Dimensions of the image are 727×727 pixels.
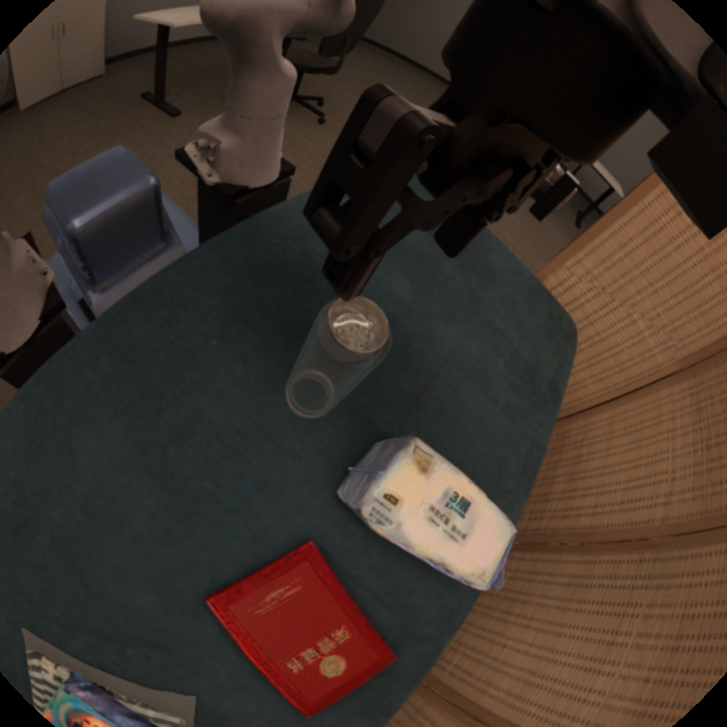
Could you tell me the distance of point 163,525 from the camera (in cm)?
30.3

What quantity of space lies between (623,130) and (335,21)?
1.657 feet

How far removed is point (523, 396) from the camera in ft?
1.915

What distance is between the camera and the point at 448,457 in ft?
1.555

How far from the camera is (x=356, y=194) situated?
0.091 metres

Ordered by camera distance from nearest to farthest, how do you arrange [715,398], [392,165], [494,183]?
[392,165], [494,183], [715,398]

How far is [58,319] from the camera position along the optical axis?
0.330 meters

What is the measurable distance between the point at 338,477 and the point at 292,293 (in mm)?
276

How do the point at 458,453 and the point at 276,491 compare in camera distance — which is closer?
the point at 276,491

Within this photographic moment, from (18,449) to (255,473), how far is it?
34.3cm

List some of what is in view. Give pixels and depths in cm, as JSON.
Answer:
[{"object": "white tissue pack", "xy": [451, 515], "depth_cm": 33.7}, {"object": "red certificate booklet", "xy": [341, 650], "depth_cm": 30.0}]

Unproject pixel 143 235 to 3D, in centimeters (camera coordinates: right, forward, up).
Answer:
(-43.8, 51.7, 25.5)

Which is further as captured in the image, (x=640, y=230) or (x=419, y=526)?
(x=640, y=230)

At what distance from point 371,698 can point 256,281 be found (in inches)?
25.17

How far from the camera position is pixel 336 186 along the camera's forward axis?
10.3 centimetres

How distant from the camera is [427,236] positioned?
2.170ft

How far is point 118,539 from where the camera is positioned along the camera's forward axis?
273 mm

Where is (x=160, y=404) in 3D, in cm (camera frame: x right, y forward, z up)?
(-25.4, 35.6, -5.2)
